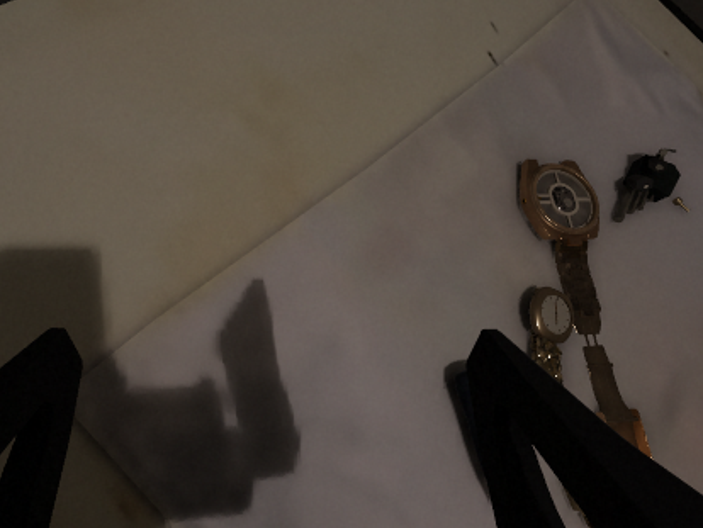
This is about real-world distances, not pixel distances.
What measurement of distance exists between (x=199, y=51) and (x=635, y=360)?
1.148ft

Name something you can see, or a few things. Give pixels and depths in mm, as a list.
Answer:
- small gold watch [545,353]: 294 mm
- large gold watch [544,197]: 334 mm

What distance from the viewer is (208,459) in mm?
216

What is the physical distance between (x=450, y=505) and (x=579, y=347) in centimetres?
13.2

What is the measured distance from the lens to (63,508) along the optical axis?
191 millimetres

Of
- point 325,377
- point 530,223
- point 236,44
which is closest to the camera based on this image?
point 325,377

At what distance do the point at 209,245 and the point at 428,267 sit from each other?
136 mm

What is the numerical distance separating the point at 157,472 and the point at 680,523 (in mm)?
209

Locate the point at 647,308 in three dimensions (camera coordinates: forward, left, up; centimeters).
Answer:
(34.4, -19.3, -3.0)

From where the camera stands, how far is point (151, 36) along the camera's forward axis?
0.285 metres

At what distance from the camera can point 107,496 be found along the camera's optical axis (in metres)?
0.199

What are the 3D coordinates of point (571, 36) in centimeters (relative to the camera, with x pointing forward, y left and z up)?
(41.5, -17.5, 18.9)

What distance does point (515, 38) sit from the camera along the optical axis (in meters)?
0.399

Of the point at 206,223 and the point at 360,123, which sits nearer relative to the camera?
the point at 206,223

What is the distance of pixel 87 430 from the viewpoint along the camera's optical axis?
0.201 metres

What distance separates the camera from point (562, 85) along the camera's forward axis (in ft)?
1.283

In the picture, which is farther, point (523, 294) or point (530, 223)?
point (530, 223)

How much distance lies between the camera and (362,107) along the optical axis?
1.062ft
